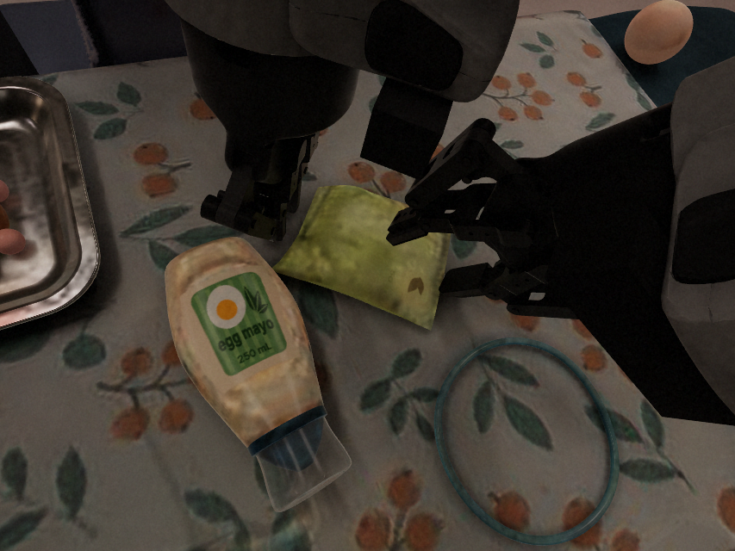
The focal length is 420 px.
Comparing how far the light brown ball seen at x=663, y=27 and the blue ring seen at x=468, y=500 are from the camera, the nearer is the blue ring.
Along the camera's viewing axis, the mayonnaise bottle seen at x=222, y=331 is twenty-three centimetres out.
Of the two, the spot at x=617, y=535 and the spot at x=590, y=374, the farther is the spot at x=590, y=374.
